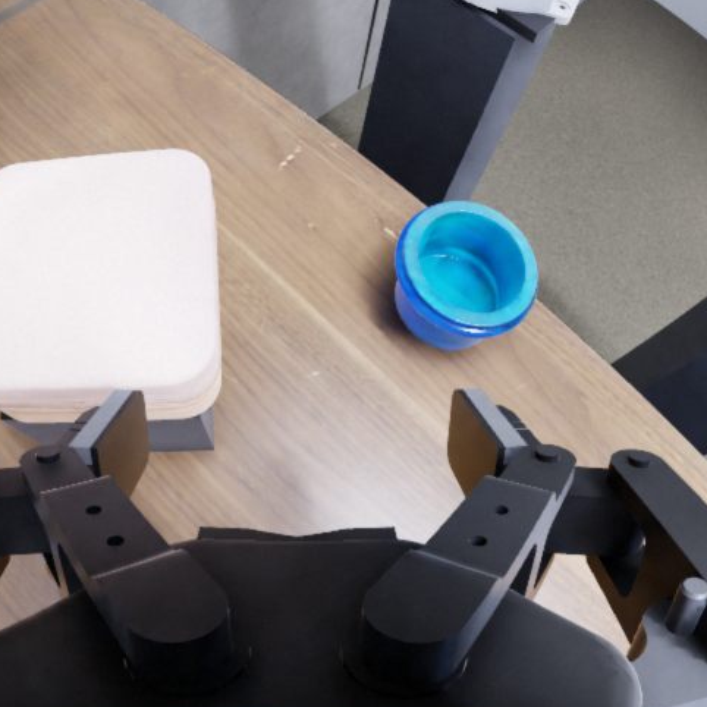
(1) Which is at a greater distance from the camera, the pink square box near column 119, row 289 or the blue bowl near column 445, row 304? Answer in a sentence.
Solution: I'd go with the blue bowl.
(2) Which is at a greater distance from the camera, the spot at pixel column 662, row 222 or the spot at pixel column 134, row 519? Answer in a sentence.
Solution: I'd go with the spot at pixel column 662, row 222.
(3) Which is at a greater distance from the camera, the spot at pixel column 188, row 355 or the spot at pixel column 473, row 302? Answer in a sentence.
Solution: I'd go with the spot at pixel column 473, row 302.
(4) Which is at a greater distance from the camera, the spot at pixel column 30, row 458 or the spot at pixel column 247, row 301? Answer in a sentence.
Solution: I'd go with the spot at pixel column 247, row 301.
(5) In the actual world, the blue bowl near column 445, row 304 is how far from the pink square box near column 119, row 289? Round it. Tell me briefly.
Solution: Just about 0.16 m.
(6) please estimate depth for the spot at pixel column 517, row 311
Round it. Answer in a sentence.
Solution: It's roughly 0.29 m from the lens.
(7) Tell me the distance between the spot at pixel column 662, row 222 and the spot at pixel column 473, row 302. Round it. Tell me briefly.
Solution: Somewhere around 1.55 m.
